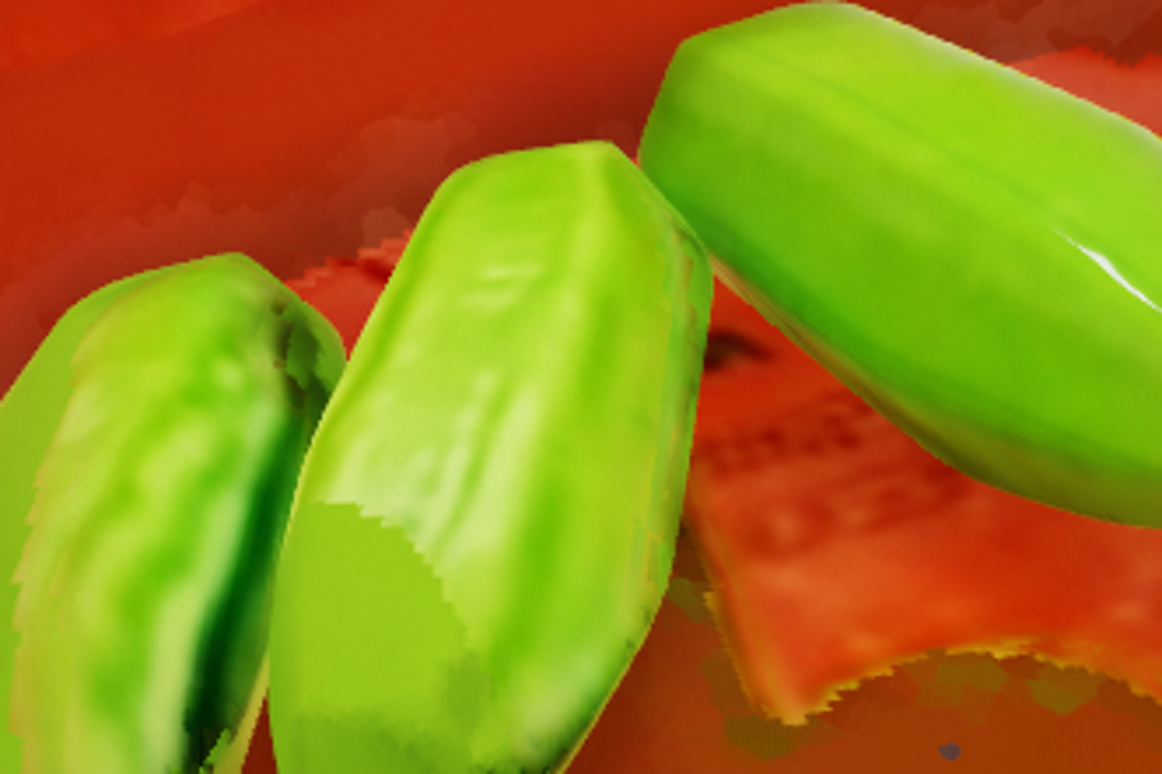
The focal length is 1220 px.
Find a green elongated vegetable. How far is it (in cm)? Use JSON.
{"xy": [1079, 383], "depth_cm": 12.9}
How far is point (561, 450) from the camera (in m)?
0.127
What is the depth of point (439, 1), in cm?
20.7
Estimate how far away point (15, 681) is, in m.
0.116
